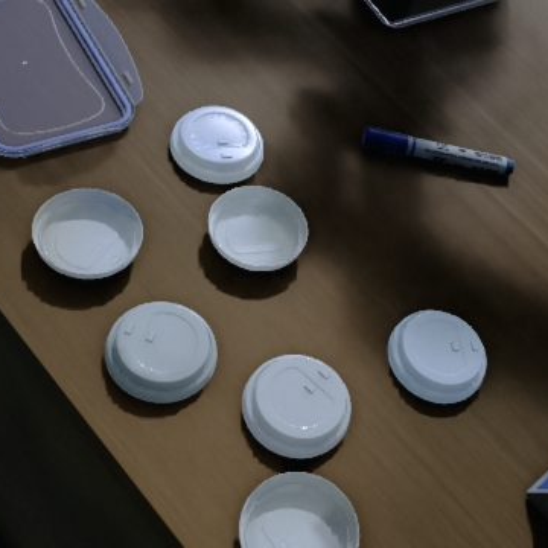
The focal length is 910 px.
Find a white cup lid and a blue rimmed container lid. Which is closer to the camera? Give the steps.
White cup lid: at (305, 388), depth ~ 66.6 cm
Blue rimmed container lid: at (69, 79), depth ~ 79.8 cm
Compare the depths: 66.6 < 79.8
Closer to the camera: white cup lid
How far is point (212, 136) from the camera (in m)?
0.780
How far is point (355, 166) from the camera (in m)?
0.825
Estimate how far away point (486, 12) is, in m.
0.999
